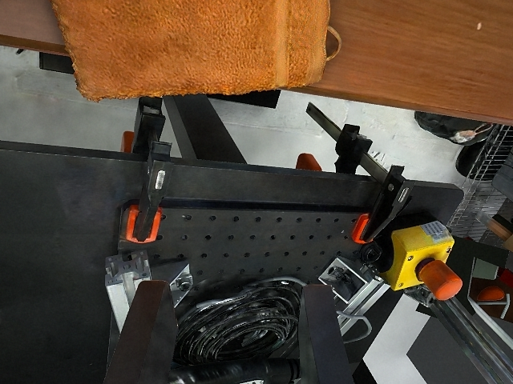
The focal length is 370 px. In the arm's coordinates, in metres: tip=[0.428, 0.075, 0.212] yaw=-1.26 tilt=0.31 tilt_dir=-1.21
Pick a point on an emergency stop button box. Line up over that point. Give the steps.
Emergency stop button box: at (418, 260)
Spot straight below the gripper: (162, 83)
Error right in the image ~ 0.276 m
Error up in the image ~ -0.246 m
Image right, in the arm's axes = (cos(yaw), sin(yaw)) = (cos(-1.26), sin(-1.26)) = (0.306, -0.952)
Image up, in the arm's axes = (-sin(yaw), cos(yaw)) = (0.952, 0.306)
Move = error right * image right + error up * image up = 0.276 * (0.306, -0.952) + (-0.246) * (0.952, 0.306) = (-0.150, -0.338) m
Goal = tip + move = (0.428, 0.075) + (-0.150, -0.338) = (0.278, -0.263) m
Distance to move = sqrt((-0.150)**2 + (-0.338)**2) = 0.370 m
Lined up before the move (within 0.02 m)? 0.370 >= 0.02, so no
